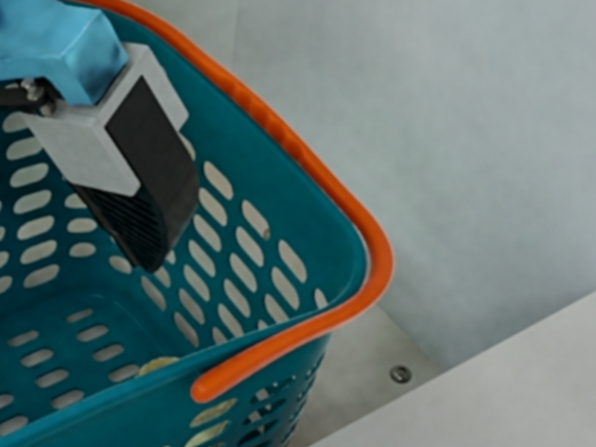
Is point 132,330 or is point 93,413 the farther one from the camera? Point 132,330
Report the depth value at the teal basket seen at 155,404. 432 mm
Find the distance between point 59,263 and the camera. 690 mm
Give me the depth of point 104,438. 427 mm
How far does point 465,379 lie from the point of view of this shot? 517 mm
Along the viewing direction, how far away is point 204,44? 753 mm
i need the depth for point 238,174 582 mm
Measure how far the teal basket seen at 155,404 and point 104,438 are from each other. 22 mm
